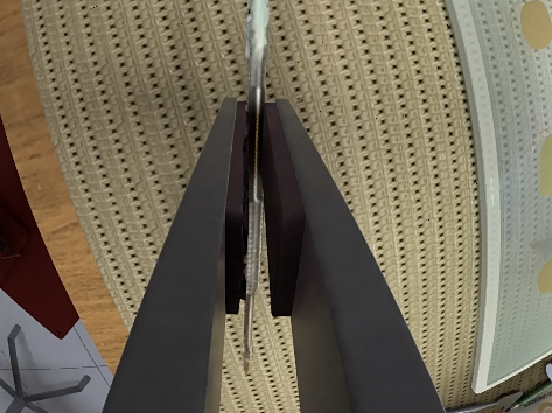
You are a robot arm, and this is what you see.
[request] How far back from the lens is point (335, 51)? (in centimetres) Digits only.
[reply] 12.1
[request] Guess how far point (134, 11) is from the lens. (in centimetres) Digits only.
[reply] 11.0
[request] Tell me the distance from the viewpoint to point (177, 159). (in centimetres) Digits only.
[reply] 12.8
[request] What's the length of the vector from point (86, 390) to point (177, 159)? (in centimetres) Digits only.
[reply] 136.7
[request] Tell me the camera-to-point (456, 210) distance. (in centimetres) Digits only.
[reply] 14.5
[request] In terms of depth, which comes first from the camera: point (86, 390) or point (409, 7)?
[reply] point (409, 7)
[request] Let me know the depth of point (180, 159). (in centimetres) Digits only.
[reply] 12.8
